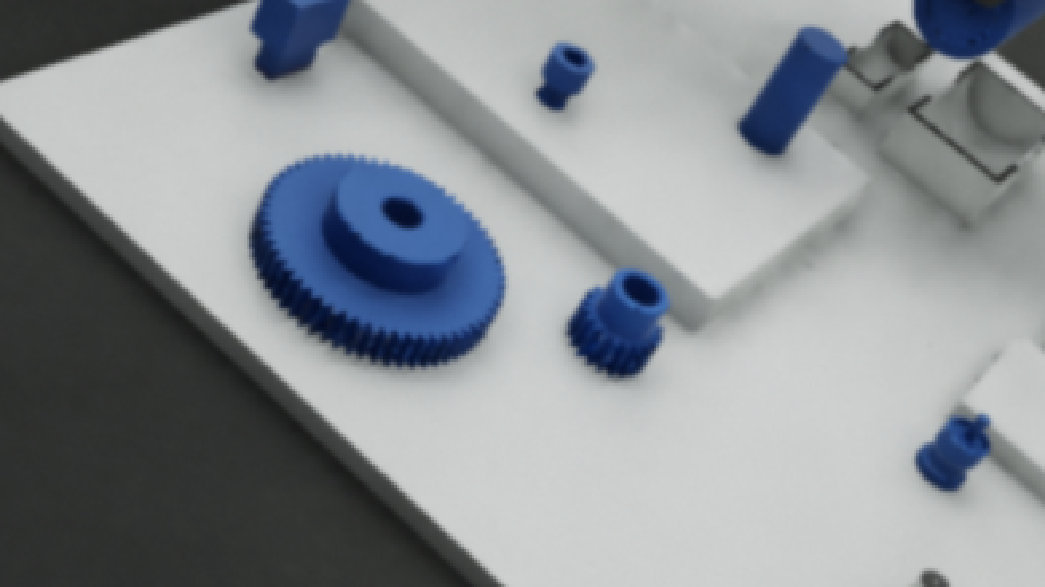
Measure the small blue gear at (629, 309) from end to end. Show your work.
Physical size ≈ 2.7 cm
Opposite edges: (593, 364), (651, 276)
Apparent size = sqrt((651 - 593)^2 + (364 - 276)^2) = 105 px
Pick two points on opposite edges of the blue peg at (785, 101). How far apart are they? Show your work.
Physical size ≈ 3.9 cm
Opposite edges: (755, 147), (830, 34)
Apparent size = sqrt((830 - 755)^2 + (147 - 34)^2) = 136 px
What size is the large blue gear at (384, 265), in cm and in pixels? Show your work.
Physical size ≈ 6.1 cm
Opposite edges: (260, 203), (492, 319)
Apparent size = sqrt((492 - 260)^2 + (319 - 203)^2) = 259 px
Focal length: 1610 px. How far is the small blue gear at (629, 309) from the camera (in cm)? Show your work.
Distance = focal length * physical size / apparent size = 1610 * 2.7 / 105 = 41.4 cm
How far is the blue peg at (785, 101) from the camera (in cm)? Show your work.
Distance = focal length * physical size / apparent size = 1610 * 3.9 / 136 = 46.2 cm
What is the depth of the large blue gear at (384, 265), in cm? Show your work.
Distance = focal length * physical size / apparent size = 1610 * 6.1 / 259 = 37.9 cm
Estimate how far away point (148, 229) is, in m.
0.373
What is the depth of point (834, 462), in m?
0.421
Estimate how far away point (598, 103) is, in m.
0.463
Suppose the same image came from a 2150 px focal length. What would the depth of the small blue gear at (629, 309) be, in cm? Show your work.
Distance = focal length * physical size / apparent size = 2150 * 2.7 / 105 = 55.3 cm
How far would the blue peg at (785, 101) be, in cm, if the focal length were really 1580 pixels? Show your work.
Distance = focal length * physical size / apparent size = 1580 * 3.9 / 136 = 45.3 cm
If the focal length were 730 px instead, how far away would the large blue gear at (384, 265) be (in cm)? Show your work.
Distance = focal length * physical size / apparent size = 730 * 6.1 / 259 = 17.2 cm
